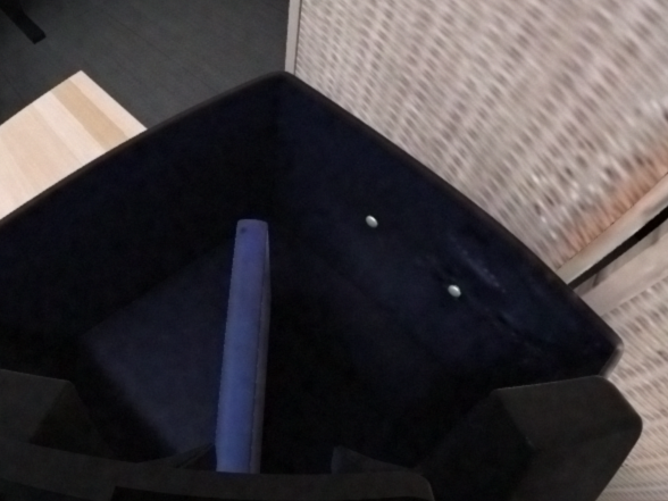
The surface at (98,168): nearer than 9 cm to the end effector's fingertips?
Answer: no
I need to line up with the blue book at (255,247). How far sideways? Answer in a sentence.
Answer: The left/right displacement of the blue book relative to the tool tip is 1.4 cm left.
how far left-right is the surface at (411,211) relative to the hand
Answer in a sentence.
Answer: For the fingers to line up with the surface at (411,211), the hand should shift 8.8 cm right.
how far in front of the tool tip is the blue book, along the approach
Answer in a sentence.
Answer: The blue book lies ahead of the gripper tips, along the gripper axis, by 14.3 cm.
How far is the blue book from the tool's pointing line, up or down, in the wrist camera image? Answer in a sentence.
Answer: To line the gripper up with the blue book in its own frame, it must move 1.9 cm up.
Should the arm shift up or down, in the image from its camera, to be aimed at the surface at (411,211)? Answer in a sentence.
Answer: Going by the hand-eye camera, the hand must shift toward the surface at (411,211) up.
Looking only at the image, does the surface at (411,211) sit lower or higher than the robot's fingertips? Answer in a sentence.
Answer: In the image, the surface at (411,211) appears higher than the robot's fingertips.
